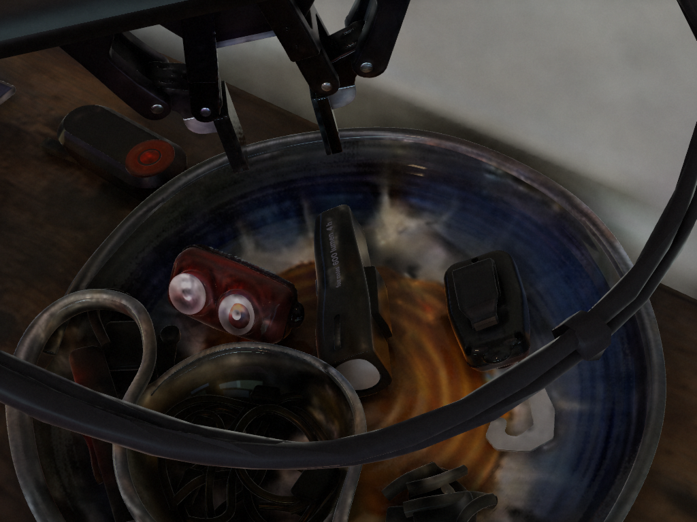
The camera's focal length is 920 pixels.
Of the white hook near [530, 444] and the black rounded block near [141, 174], which is a longer way from the camera? -> The black rounded block
distance from camera to point [312, 421] in cm? Roughly is fine. Write numbers in words. -> Forty centimetres
I want to know how far the tangled gray strips near [448, 498] is from the camera. Give it in cm. Roughly is fine. Write numbers in words. -> Thirty-six centimetres
In this picture, how far from the camera is point [343, 111] in cm? Roughly is fine. Write numbers in words. -> Fifty-five centimetres
